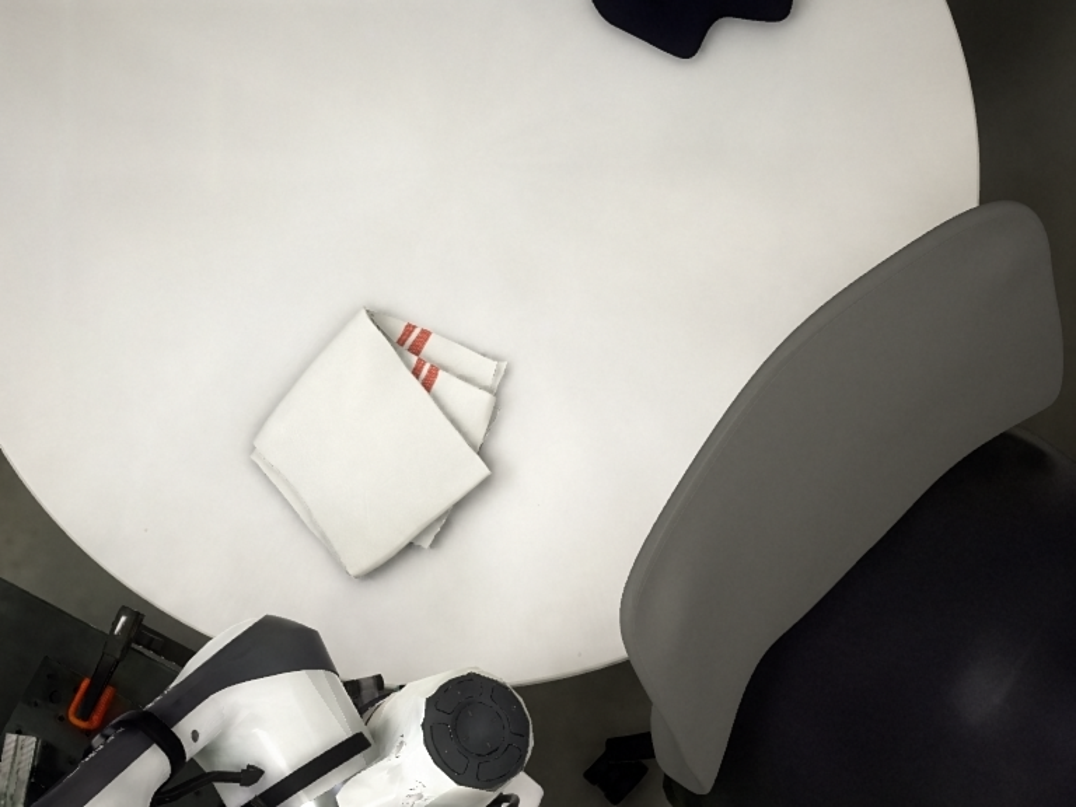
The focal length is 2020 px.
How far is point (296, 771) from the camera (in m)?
1.161
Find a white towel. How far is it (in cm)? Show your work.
Location: (391, 460)
Edge pixels: (308, 527), (461, 346)
Size in pixels = √((461 - 308)² + (527 - 346)²) = 237 px
Real size ≈ 19.9 cm
Depth = focal length × real size / size in pixels = 2020 × 19.9 / 237 = 169.6 cm
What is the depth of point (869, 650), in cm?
191.5
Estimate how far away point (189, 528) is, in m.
1.694
